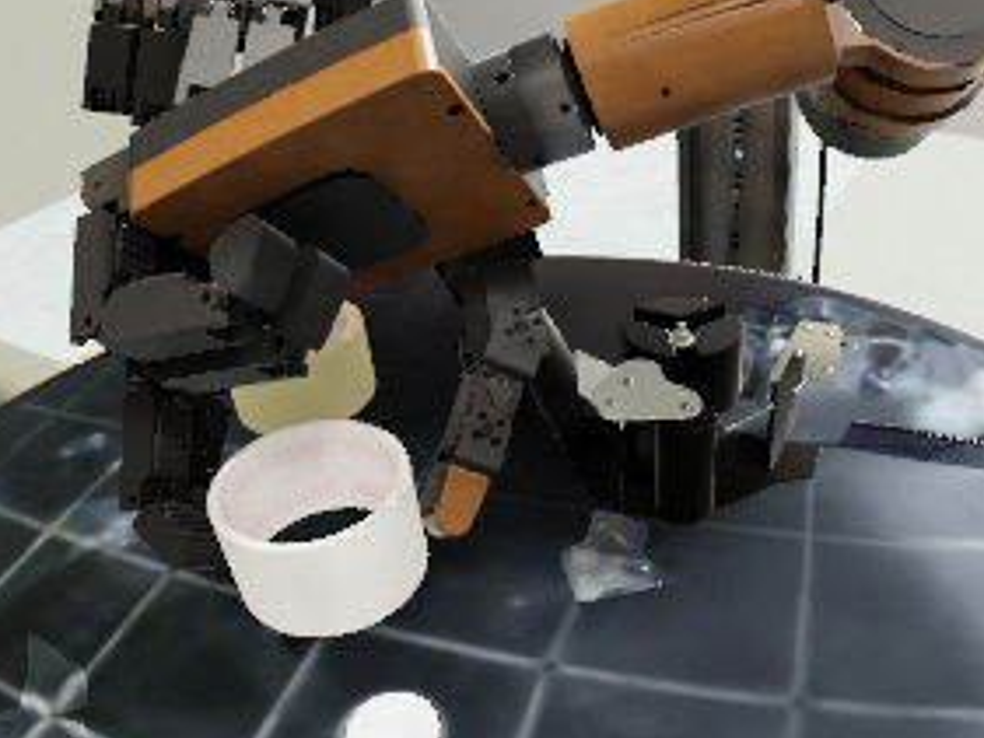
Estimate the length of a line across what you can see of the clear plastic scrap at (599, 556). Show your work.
Actual size ≈ 3.9 cm
Edges: (560, 566), (644, 546)
Size in the image = √((644 − 560)² + (566 − 546)²) = 86 px
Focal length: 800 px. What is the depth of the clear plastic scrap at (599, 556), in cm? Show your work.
Depth = focal length × actual size / size in the image = 800 × 3.9 / 86 = 36.3 cm
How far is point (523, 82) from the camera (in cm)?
25.2
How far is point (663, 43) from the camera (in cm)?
23.9
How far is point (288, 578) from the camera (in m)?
0.279
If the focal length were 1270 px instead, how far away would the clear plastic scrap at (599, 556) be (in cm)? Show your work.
Depth = focal length × actual size / size in the image = 1270 × 3.9 / 86 = 57.6 cm
